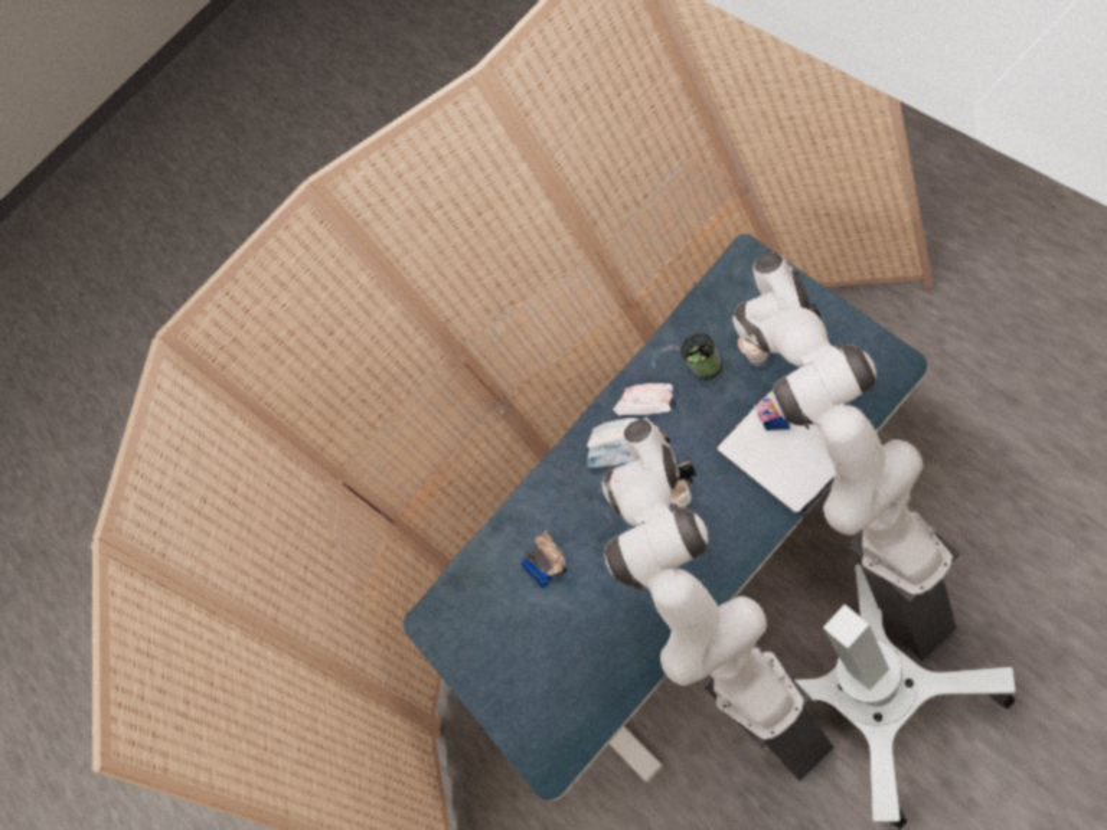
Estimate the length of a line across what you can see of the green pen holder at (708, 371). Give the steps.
Actual size ~ 13.1 cm
Edge pixels: (692, 335), (710, 378)
Size in pixels = sqrt((710 - 692)**2 + (378 - 335)**2) = 47 px
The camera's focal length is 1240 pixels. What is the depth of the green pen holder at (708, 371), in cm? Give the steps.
Distance = focal length * actual size / size in pixels = 1240 * 13.1 / 47 = 345.6 cm
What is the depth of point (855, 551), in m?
3.09
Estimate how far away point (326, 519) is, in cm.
349.0
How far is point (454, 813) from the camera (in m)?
3.92
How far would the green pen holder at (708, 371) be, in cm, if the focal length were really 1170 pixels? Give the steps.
Distance = focal length * actual size / size in pixels = 1170 * 13.1 / 47 = 326.1 cm
